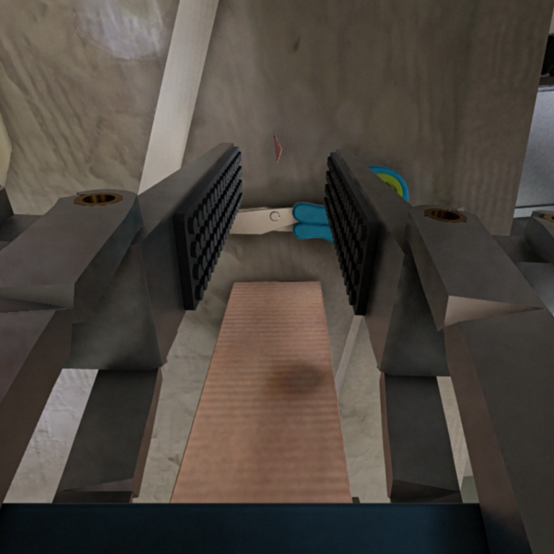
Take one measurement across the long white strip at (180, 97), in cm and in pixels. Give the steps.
Actual size ≈ 1.7 cm
Edge pixels: (159, 93), (195, 101)
Size in pixels = √((195 − 159)² + (101 − 93)²) = 37 px
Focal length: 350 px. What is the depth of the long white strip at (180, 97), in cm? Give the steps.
Depth = focal length × actual size / size in pixels = 350 × 1.7 / 37 = 16.1 cm
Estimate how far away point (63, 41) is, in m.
0.159
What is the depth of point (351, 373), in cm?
26.2
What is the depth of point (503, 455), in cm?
1.8
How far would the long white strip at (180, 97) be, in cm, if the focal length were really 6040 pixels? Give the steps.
Depth = focal length × actual size / size in pixels = 6040 × 1.7 / 37 = 277.5 cm
